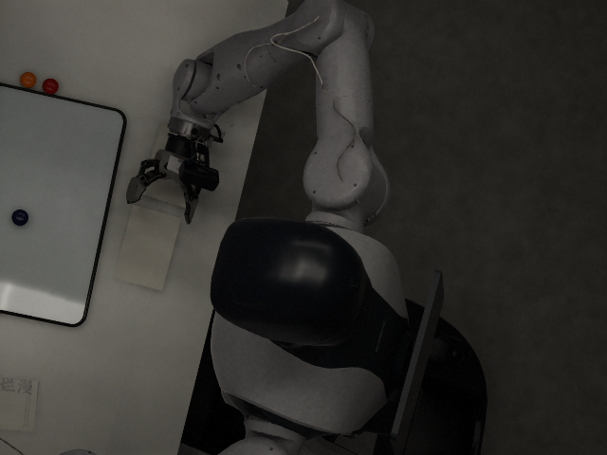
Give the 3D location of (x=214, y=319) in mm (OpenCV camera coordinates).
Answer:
(-138, 144, 2512)

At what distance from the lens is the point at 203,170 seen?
280.1cm

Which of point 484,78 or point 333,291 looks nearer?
point 333,291

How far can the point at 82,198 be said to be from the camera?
2.979 metres

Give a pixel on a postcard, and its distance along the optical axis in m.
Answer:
[149, 225], 2.997 m

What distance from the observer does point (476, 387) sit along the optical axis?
11.430 feet

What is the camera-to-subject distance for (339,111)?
8.419 ft

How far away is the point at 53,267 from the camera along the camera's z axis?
2946mm

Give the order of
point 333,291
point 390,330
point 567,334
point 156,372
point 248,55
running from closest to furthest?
point 333,291 → point 390,330 → point 248,55 → point 156,372 → point 567,334

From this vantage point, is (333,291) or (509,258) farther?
(509,258)

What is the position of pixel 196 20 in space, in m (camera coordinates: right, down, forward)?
(-0.204, -0.396, 3.087)

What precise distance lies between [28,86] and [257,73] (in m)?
0.485

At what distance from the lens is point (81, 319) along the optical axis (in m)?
2.939

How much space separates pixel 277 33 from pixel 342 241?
0.663m

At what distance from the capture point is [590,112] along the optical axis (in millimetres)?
4033

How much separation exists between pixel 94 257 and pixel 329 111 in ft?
2.054

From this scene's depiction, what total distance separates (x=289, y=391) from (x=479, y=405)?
1.221 metres

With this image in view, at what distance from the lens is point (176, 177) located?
2878 mm
